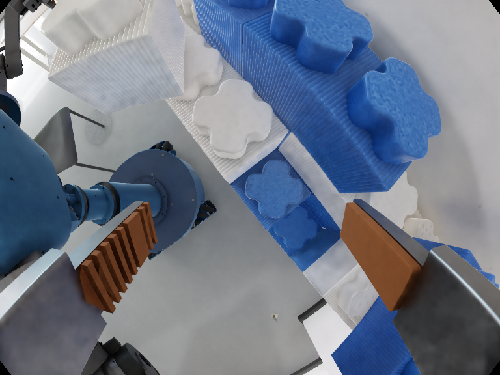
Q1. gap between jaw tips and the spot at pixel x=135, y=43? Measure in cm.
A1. 21.7

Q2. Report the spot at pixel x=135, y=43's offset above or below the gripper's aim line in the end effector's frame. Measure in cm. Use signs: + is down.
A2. -12.3

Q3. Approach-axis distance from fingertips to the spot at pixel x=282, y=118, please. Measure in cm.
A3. 32.9

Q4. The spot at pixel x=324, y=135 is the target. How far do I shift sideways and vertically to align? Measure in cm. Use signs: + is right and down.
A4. [11.1, -1.3]

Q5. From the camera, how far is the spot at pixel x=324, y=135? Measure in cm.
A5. 28.7

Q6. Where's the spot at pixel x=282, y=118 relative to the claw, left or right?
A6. right

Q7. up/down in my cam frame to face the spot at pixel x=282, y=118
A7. up

